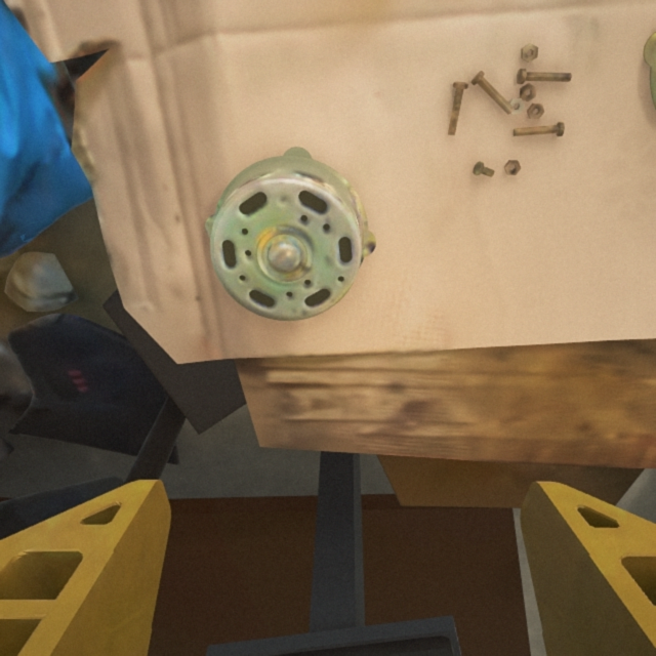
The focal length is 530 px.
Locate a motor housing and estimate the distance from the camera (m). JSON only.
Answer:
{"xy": [284, 242], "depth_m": 0.257}

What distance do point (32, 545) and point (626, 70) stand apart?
0.957 ft

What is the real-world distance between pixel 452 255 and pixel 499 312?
1.81 inches

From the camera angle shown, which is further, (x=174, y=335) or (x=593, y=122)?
(x=174, y=335)

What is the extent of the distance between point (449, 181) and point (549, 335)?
112 millimetres

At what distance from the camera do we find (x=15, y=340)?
824 mm

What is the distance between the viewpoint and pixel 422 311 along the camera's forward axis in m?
0.310

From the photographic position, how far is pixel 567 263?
0.294m

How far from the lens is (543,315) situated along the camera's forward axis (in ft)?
1.013

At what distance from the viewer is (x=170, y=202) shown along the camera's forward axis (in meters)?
0.284

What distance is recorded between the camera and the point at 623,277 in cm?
29.6

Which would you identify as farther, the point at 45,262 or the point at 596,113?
the point at 45,262

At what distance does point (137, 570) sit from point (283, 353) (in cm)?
23.3

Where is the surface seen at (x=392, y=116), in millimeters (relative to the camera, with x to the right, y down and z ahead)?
(31, -103, 261)

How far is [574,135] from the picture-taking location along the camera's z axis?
0.861 ft

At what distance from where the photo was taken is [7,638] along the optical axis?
7.6 centimetres

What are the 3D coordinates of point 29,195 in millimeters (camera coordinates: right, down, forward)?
(-381, -169, 681)

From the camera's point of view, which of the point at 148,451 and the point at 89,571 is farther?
the point at 148,451
